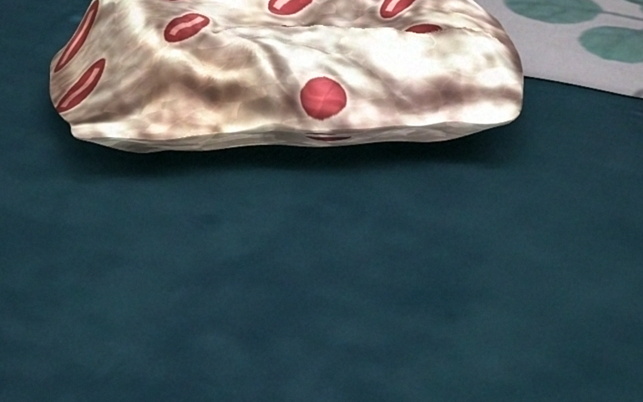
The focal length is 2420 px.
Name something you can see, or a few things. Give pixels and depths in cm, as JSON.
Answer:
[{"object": "shiny cream snack packet", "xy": [402, 36], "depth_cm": 79.0}]

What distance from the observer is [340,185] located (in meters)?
0.765

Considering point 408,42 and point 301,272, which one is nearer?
point 301,272

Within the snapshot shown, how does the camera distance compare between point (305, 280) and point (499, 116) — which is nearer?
point (305, 280)

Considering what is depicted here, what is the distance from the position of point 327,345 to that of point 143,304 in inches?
2.24

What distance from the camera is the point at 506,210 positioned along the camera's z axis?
2.472 feet

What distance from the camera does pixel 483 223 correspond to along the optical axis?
745 millimetres

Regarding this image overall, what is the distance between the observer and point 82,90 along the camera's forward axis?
787 millimetres

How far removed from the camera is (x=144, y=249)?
72.4 cm

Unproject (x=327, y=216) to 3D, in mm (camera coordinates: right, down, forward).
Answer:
(2, 5, 747)

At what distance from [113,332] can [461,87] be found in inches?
6.39

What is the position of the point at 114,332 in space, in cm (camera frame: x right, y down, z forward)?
(-5.8, 3.7, 68.1)

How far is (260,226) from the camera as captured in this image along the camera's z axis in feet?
2.426

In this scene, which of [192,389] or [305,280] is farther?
[305,280]

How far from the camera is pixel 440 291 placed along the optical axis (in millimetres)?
707

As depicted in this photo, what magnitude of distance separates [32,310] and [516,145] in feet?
0.613

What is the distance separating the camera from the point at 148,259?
0.719 meters

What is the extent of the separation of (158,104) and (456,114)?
0.095m
